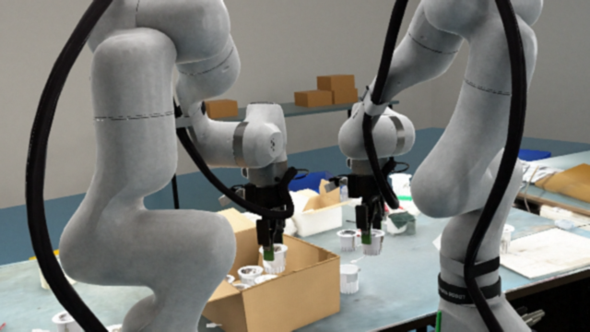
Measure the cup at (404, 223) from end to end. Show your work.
Actual size ≈ 9.2 cm
Endpoints: (387, 223), (416, 223)
Apparent size = 416 - 387 = 29 px
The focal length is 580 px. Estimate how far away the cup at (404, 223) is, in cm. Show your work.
Distance = focal length · actual size / apparent size = 580 · 9.2 / 29 = 184.0 cm
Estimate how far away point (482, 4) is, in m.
0.974
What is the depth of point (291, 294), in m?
1.276
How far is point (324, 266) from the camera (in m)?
1.320
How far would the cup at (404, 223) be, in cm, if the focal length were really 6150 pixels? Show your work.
Distance = focal length · actual size / apparent size = 6150 · 9.2 / 29 = 1951.0 cm
